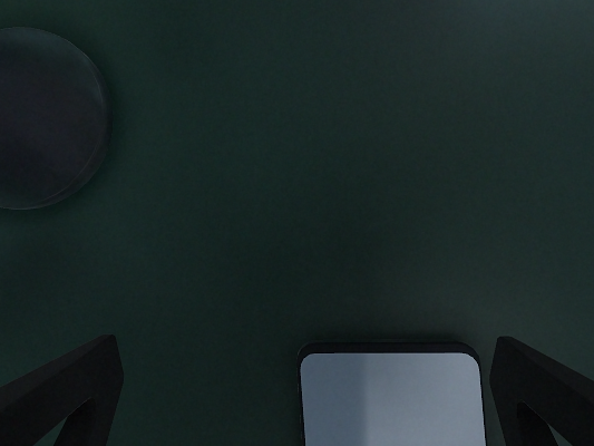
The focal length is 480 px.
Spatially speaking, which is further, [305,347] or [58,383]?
[305,347]

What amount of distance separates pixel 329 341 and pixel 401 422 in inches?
1.51

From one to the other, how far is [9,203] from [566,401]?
0.621ft

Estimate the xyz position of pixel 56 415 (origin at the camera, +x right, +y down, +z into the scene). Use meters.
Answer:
(-0.044, 0.035, 0.088)

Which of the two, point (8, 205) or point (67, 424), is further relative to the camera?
point (8, 205)

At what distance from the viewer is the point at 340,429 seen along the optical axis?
6.83 inches

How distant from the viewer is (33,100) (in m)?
0.182

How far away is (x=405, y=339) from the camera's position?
18.0 cm

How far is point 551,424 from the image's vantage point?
8.7cm

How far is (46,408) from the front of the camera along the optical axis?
85 millimetres

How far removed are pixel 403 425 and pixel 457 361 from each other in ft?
0.098

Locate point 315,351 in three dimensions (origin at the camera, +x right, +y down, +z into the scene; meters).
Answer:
(0.007, 0.047, 0.175)

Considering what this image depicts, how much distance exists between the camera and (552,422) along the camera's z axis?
0.086 m

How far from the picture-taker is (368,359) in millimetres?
174

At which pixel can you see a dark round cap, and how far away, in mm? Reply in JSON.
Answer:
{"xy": [25, 117], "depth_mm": 182}

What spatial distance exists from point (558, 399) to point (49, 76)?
0.192 m

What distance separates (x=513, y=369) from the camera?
101 mm

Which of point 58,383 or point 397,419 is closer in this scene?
point 58,383
